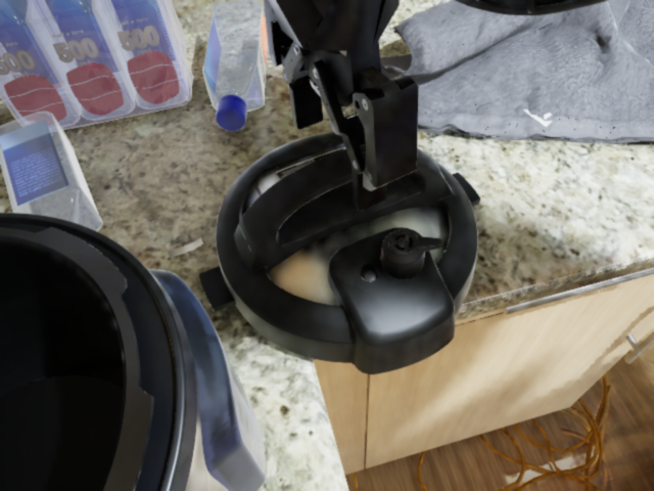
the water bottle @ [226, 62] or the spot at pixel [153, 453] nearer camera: spot at pixel [153, 453]
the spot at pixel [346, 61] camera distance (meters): 0.273
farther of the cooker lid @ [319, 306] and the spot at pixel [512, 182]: spot at pixel [512, 182]
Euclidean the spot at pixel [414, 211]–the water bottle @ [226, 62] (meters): 0.265
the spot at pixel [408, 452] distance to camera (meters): 1.054
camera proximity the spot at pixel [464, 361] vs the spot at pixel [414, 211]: spot at pixel [414, 211]
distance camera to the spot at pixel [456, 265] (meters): 0.405
